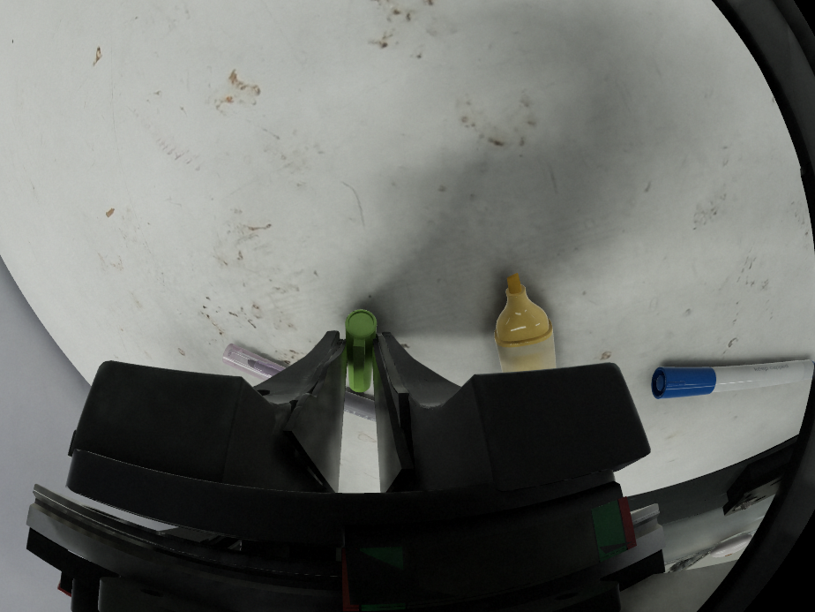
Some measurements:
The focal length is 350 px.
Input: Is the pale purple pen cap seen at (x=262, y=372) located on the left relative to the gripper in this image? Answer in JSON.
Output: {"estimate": true}
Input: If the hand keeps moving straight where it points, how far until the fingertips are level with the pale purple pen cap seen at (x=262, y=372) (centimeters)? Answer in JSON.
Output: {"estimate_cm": 0.5}
